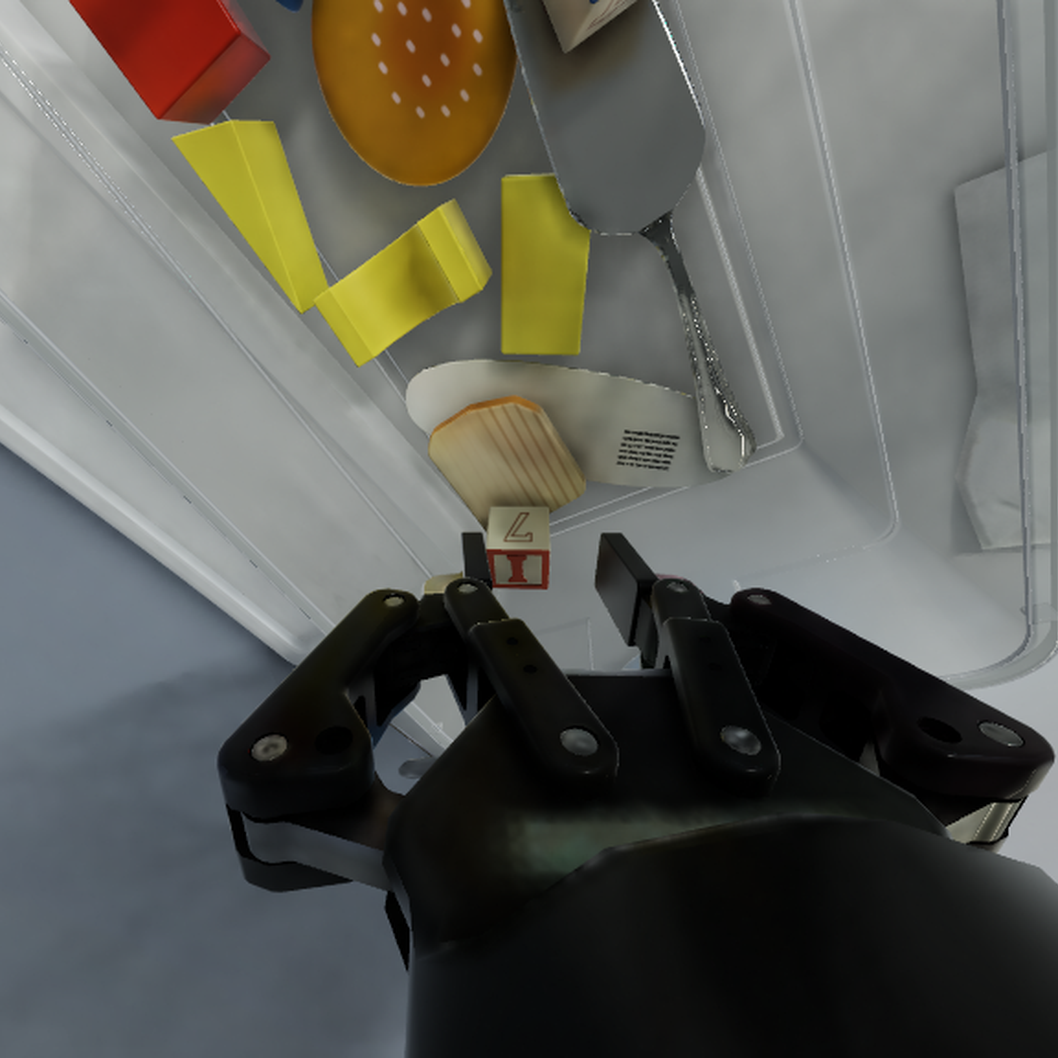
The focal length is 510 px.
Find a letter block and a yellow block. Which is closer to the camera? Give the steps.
Letter block: pixel (528, 542), depth ~ 23.7 cm
Yellow block: pixel (368, 296), depth ~ 19.9 cm
Depths: 19.9 < 23.7
Answer: yellow block
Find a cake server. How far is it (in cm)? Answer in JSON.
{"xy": [608, 83], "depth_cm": 15.6}
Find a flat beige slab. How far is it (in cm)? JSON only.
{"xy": [647, 432], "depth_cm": 22.9}
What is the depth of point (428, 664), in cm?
12.5
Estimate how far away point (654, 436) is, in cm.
22.9
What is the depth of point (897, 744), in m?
0.087
